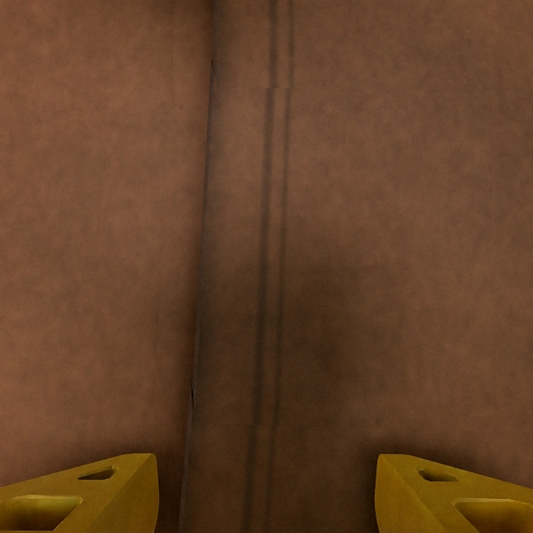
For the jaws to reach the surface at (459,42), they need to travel 5 centimetres right, 8 centimetres up and 5 centimetres forward.
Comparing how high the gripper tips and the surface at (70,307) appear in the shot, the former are lower.
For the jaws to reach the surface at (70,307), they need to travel 5 centimetres left, 2 centimetres up and 3 centimetres forward.
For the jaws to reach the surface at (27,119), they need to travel 6 centimetres left, 7 centimetres up and 5 centimetres forward.
